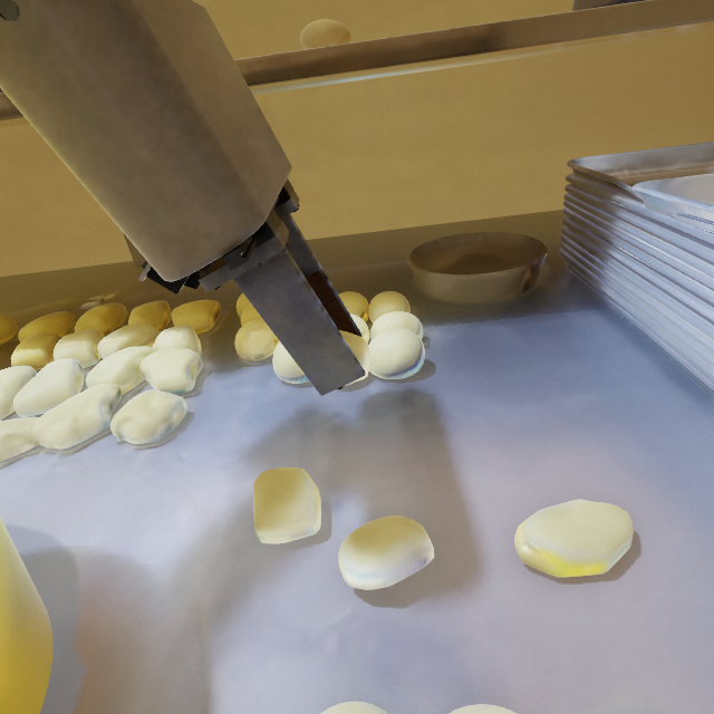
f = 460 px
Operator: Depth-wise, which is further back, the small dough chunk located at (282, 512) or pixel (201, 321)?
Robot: pixel (201, 321)
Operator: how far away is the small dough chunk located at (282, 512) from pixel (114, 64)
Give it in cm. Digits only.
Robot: 19.9
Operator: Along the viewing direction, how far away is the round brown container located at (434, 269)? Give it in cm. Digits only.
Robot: 52.9
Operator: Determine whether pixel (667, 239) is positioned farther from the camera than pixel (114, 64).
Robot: yes
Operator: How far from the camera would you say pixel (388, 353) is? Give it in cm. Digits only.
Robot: 36.4
